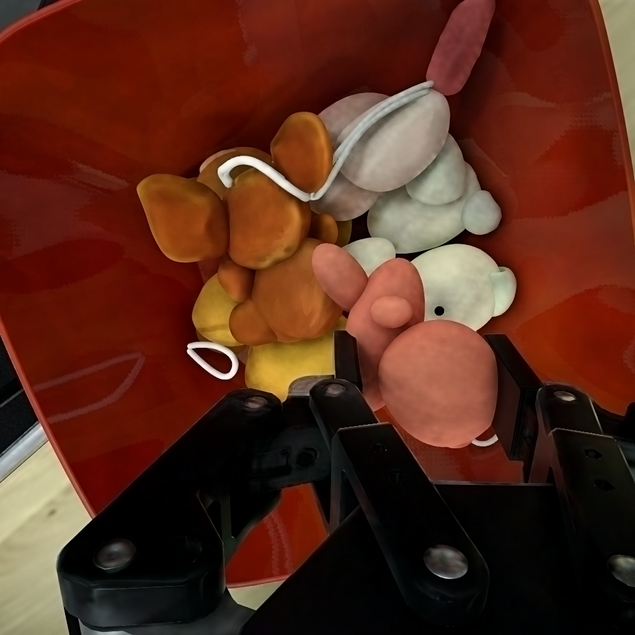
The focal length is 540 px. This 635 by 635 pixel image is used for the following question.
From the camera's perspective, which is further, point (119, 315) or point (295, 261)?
point (119, 315)

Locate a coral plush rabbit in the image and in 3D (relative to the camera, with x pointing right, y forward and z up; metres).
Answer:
[444, 377], at (0.034, 0.144, -0.016)

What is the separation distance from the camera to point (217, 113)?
210 millimetres

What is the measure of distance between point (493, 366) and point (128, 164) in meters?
0.156

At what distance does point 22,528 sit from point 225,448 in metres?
0.236

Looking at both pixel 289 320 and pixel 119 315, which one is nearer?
pixel 289 320

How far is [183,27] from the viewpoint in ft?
0.556

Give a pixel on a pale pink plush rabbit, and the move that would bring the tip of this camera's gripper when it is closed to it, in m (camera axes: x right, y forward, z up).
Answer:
(358, 126), offset (-0.018, 0.003, 0.076)

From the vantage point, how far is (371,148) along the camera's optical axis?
0.600 ft

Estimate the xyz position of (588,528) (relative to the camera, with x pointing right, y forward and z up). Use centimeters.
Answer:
(4.1, 8.0, -3.2)

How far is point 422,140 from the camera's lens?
7.23 inches

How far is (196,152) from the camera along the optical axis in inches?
8.80

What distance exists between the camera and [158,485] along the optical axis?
0.306 feet

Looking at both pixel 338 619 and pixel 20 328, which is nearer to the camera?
pixel 338 619

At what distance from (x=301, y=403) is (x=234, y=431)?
25 mm

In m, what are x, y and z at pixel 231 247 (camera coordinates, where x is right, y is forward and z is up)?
(-0.029, 0.182, 0.024)

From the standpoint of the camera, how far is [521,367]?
145 mm

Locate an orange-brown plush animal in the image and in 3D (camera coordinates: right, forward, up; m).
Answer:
(269, 234), at (-0.016, 0.180, 0.028)

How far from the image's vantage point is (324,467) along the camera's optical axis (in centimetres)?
12.6

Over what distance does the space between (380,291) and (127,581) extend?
0.107 metres
